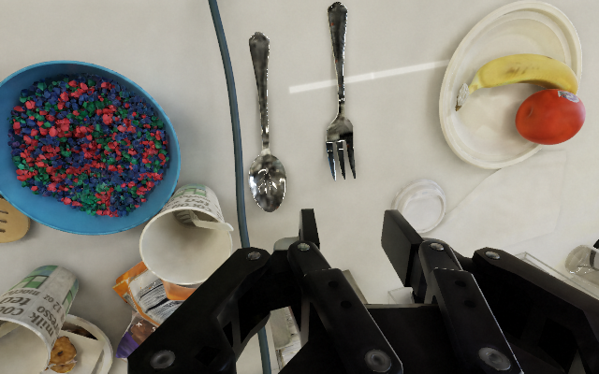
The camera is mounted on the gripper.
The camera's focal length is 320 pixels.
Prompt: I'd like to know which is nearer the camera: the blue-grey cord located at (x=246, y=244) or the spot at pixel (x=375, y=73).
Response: the blue-grey cord located at (x=246, y=244)

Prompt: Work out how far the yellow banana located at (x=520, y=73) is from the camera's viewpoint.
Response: 43.0 centimeters

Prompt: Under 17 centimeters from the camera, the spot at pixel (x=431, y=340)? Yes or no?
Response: yes

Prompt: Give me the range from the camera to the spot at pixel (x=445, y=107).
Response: 43.7 centimeters

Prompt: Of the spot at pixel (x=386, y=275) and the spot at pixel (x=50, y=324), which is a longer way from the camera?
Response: the spot at pixel (x=386, y=275)

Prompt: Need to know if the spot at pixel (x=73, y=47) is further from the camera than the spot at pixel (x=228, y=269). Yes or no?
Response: yes

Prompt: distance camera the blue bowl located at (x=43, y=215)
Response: 33.7 centimeters

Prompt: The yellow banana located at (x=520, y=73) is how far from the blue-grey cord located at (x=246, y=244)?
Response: 41.7 centimeters

